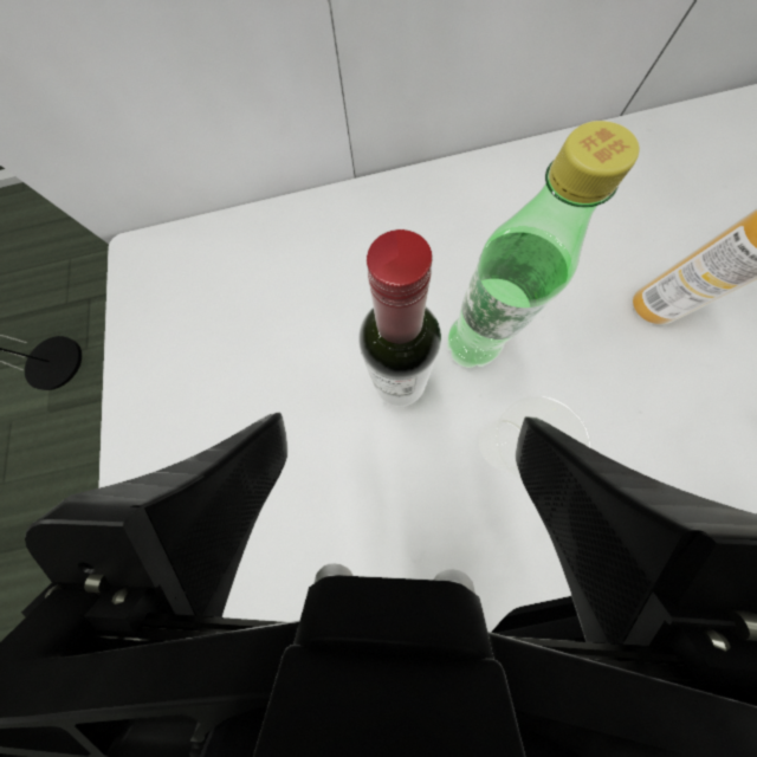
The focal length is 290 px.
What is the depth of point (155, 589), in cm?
6.4
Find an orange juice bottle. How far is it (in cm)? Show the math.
Position in the image: (703, 278)
Edge pixels: (691, 253), (721, 297)
Apparent span = sqrt((721 - 691)^2 + (297 - 253)^2) = 53 px
True span: about 5.2 cm
Distance = focal length * true span / apparent span = 290 * 5.2 / 53 = 28.5 cm
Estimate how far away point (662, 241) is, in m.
0.377
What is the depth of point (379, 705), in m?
0.024
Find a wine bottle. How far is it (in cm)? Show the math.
Position in the image: (407, 341)
Edge pixels: (364, 318), (436, 318)
Apparent span = 436 - 364 = 72 px
True span: about 5.0 cm
Distance = focal length * true span / apparent span = 290 * 5.0 / 72 = 20.1 cm
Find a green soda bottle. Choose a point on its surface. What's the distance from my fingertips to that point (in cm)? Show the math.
Where the fingertips would meet: pixel (398, 433), depth: about 12.5 cm
Green soda bottle: pixel (544, 234), depth: about 15.8 cm
Ahead = object depth - fingertip depth = 15.8 - 12.5 = 3.3 cm
Right of the fingertips: about 8.2 cm
Down from the fingertips: about -10.1 cm
Distance = sqrt(ahead^2 + right^2 + down^2) = sqrt(3.3^2 + 8.2^2 + (-10.1)^2) = 13.4 cm
